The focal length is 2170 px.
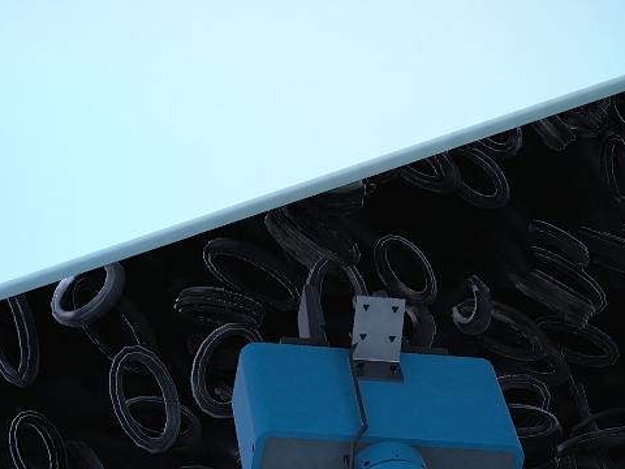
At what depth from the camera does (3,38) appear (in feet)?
2.656

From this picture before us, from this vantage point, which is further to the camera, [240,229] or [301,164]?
[240,229]

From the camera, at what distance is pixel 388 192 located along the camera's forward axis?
137.7cm

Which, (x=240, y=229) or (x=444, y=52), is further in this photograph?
(x=240, y=229)

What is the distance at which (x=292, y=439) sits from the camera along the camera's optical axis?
43.61 inches

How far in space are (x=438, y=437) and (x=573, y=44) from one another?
1.197ft

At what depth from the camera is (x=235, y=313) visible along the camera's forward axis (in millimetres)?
1280

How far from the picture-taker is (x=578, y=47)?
2.636 feet

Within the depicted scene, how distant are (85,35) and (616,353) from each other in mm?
634

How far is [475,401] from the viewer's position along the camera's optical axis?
1158mm

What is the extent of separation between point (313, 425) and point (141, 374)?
0.228 metres

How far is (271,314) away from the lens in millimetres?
1302

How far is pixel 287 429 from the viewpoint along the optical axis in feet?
3.628

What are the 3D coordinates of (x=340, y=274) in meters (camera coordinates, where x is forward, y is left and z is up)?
(1.280, -0.016, -0.023)

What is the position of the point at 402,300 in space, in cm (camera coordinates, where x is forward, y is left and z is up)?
(117.2, -4.9, -3.5)

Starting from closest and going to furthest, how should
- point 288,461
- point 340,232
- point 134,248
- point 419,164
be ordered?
point 134,248
point 288,461
point 340,232
point 419,164

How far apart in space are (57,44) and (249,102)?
7.6 centimetres
